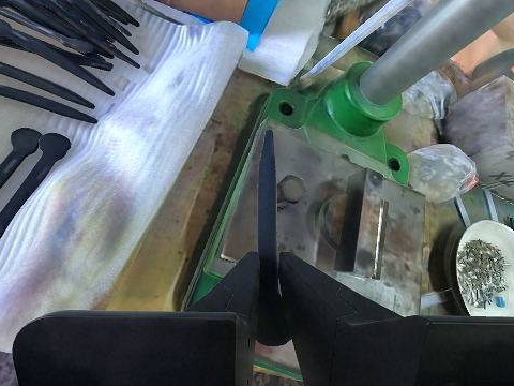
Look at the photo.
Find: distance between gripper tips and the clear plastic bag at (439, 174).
The gap is 24.1 cm.
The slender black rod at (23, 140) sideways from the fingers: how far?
Just about 16.2 cm left.
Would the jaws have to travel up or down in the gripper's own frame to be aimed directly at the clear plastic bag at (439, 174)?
In the gripper's own frame, pointing straight at the clear plastic bag at (439, 174) requires the gripper to move up.
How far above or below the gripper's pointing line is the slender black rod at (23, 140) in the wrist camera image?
Moving 4.8 cm up aligns it.
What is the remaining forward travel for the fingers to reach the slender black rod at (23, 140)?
The slender black rod at (23, 140) is 8.1 cm ahead.
